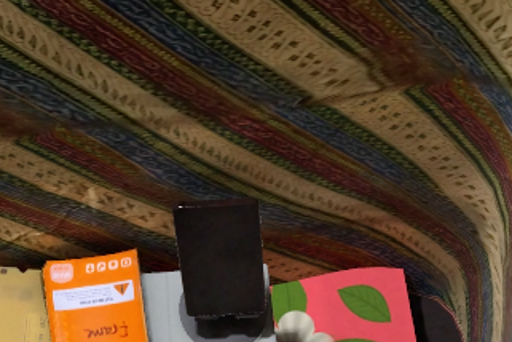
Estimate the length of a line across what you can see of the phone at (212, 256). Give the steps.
True size: about 7.2 cm
Edges: (179, 259), (262, 254)
Size in the image = sqrt((262 - 179)^2 + (259 - 254)^2) = 83 px
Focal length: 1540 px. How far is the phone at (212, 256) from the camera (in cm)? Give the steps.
Depth = focal length * true size / size in the image = 1540 * 7.2 / 83 = 133.6 cm
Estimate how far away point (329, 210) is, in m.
1.441
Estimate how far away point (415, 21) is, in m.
1.085
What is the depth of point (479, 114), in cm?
124.0
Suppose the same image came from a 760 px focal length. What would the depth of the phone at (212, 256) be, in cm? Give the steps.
Depth = focal length * true size / size in the image = 760 * 7.2 / 83 = 65.9 cm
